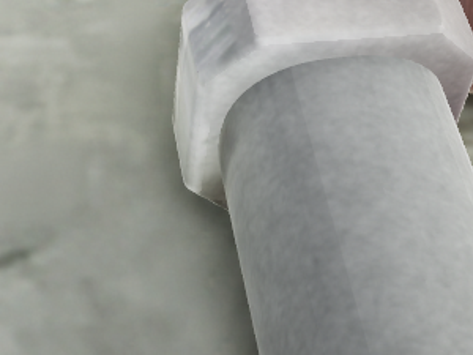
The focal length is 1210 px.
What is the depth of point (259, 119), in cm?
27.2
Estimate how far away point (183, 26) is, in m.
0.292
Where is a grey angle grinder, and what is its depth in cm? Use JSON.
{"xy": [360, 229], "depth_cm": 24.5}
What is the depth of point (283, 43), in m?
0.271
